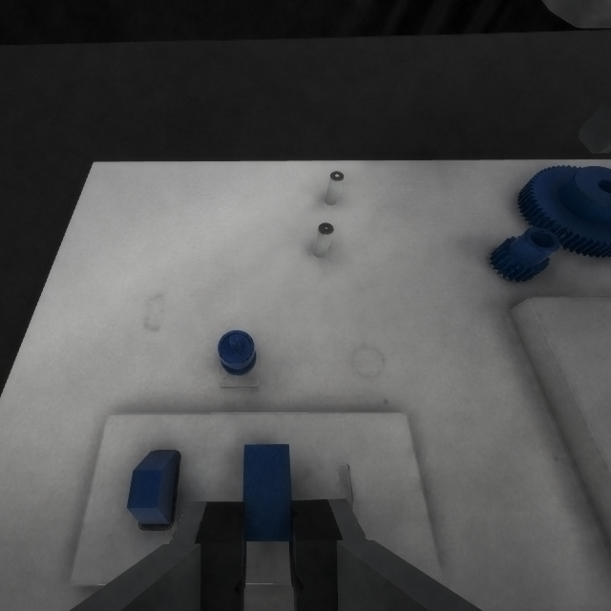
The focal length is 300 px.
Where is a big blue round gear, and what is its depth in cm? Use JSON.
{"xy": [601, 221], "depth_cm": 15.9}
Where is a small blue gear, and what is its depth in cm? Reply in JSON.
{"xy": [509, 255], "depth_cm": 15.0}
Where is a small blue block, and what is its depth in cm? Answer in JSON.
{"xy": [158, 501], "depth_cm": 9.0}
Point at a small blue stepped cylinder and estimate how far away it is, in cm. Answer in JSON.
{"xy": [242, 354], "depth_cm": 11.0}
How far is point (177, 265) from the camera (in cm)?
16.0
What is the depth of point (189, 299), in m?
0.150
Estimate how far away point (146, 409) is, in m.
0.126
